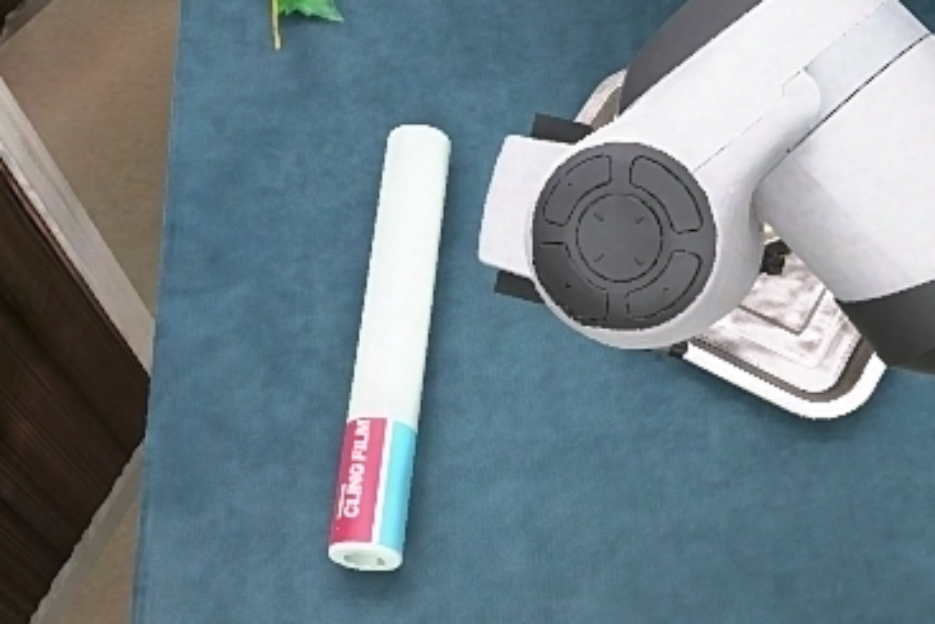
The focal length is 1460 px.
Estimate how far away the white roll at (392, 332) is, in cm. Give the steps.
Physical size ≈ 29.8 cm
Opposite edges: (363, 570), (419, 124)
Apparent size = √((419 − 363)² + (570 − 124)²) = 450 px
Distance = focal length × physical size / apparent size = 1460 × 29.8 / 450 = 96.7 cm
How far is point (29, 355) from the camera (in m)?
1.276
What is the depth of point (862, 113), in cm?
53.1
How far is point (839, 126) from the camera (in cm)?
53.3
